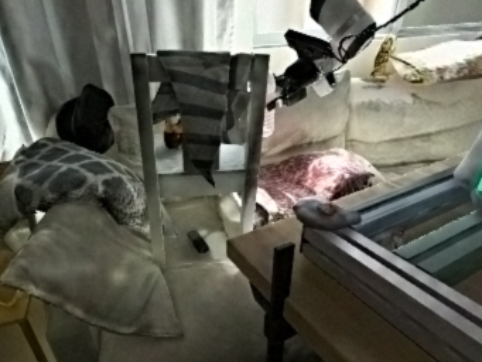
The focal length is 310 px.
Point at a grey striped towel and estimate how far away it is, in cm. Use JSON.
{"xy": [204, 98], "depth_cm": 57.6}
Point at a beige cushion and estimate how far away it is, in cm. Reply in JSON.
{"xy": [110, 283], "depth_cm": 59.4}
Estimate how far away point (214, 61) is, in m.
0.57
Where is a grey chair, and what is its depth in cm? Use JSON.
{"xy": [228, 177], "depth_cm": 71.7}
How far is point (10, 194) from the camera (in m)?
0.70
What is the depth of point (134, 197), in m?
0.82
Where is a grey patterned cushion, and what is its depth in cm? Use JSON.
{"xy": [53, 171], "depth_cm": 74.2}
